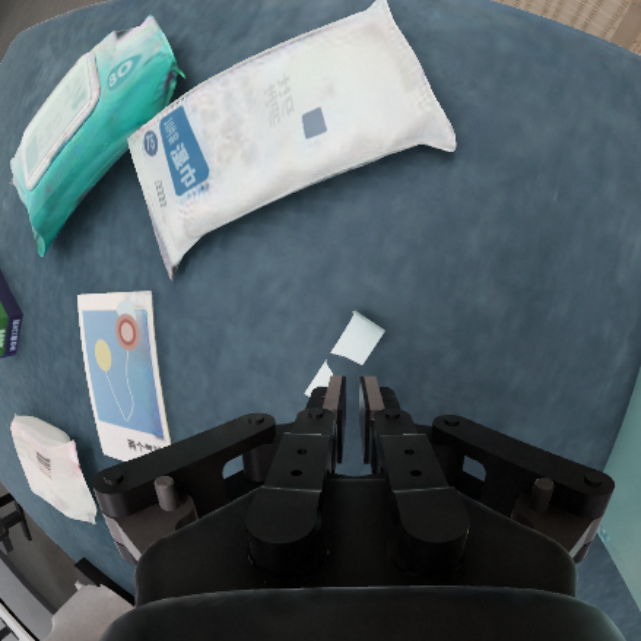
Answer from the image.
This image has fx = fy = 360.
<question>When you look at this photo, can you tell me which of the two, pixel (72, 444) or the thin curved strip at (361, 329), is positioned farther away from the camera that took it? Answer in a sentence.</question>
<answer>Pixel (72, 444) is deeper.</answer>
<question>Out of the green wet wipes pack at (98, 123) and the white tissue pack at (62, 486), which one is the farther away? Answer in a sentence.</question>
<answer>My answer is the white tissue pack.</answer>
<question>What is the depth value of pixel (624, 494) in centimetres? No need to be exact. Tell me briefly.</question>
<answer>Roughly 14 centimetres.</answer>
<question>Which is more close to camera, pixel (402, 111) or pixel (167, 549)? Answer in a sentence.</question>
<answer>Pixel (167, 549) is closer to the camera.</answer>
<question>is pixel (498, 478) closer than 3 centimetres to the camera
(yes/no)</question>
<answer>no</answer>
<question>What's the range from the camera to pixel (396, 95) in centimetres? No need to be exact. Tell me briefly.</question>
<answer>16 centimetres from the camera.</answer>
<question>How far off is the thin curved strip at (361, 329) from pixel (72, 444) in centimetres? No need to be exact. Tell me briefly.</question>
<answer>Best guess: 29 centimetres.</answer>
